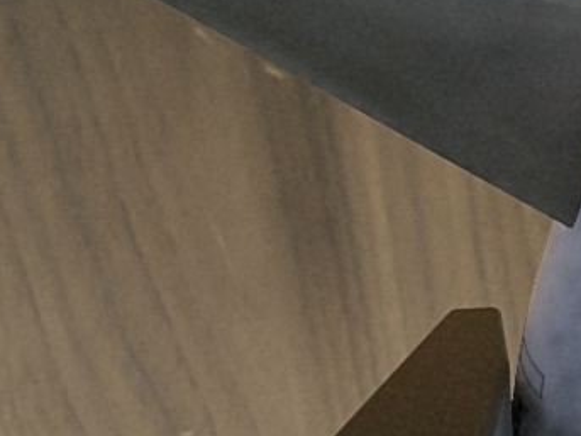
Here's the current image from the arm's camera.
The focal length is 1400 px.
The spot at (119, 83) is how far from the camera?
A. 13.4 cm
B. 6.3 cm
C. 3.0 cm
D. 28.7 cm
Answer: D
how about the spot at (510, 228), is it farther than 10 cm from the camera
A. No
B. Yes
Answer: B
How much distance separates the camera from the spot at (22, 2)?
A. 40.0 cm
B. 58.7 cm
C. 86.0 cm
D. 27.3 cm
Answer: D
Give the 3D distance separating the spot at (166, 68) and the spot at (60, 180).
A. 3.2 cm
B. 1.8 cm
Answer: A
